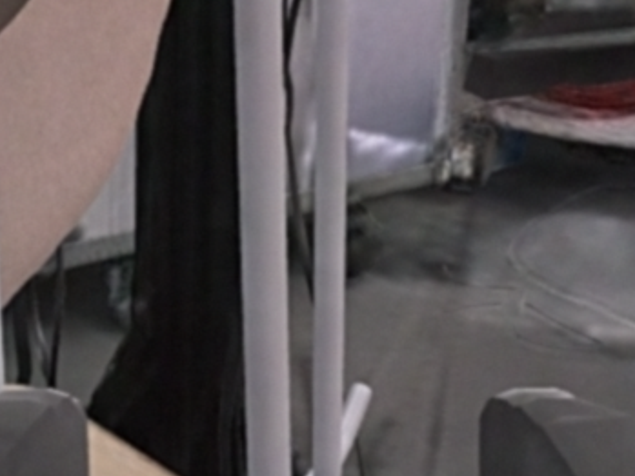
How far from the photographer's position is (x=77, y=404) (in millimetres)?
122

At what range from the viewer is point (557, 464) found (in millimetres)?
106

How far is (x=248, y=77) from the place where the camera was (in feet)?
0.46

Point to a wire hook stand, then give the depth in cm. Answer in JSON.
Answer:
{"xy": [255, 108], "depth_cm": 14.0}

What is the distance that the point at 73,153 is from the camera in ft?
1.26

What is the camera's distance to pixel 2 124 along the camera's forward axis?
0.38 m
